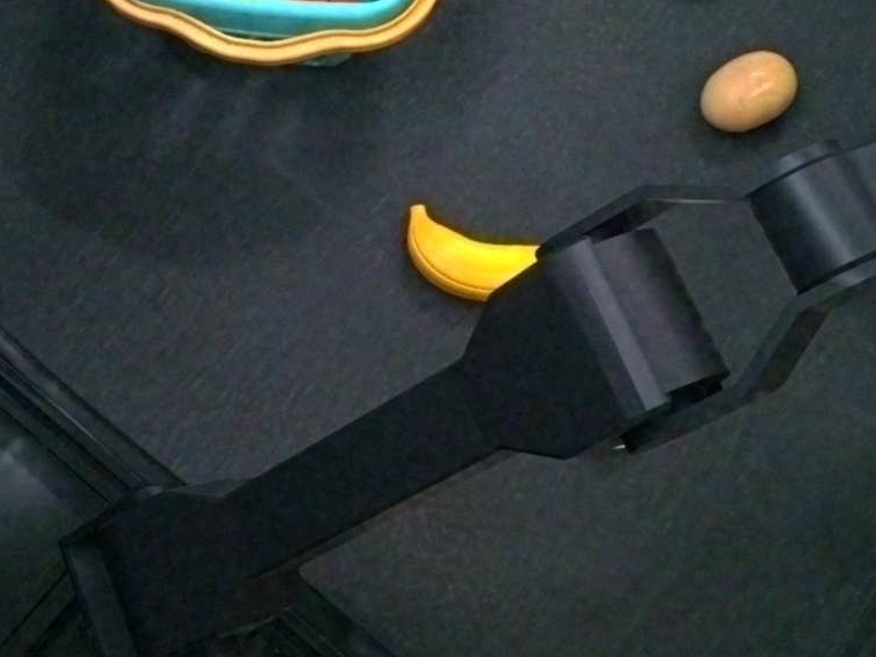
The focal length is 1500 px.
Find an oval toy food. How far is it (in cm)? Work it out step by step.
Location: (757, 92)
Edges: (702, 114), (792, 69)
Apparent size = √((792 - 702)² + (114 - 69)²) = 101 px
True size ≈ 5.7 cm
Depth = focal length × true size / apparent size = 1500 × 5.7 / 101 = 84.7 cm
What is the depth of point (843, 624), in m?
0.81
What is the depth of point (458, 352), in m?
0.86
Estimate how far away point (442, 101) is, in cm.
91.0
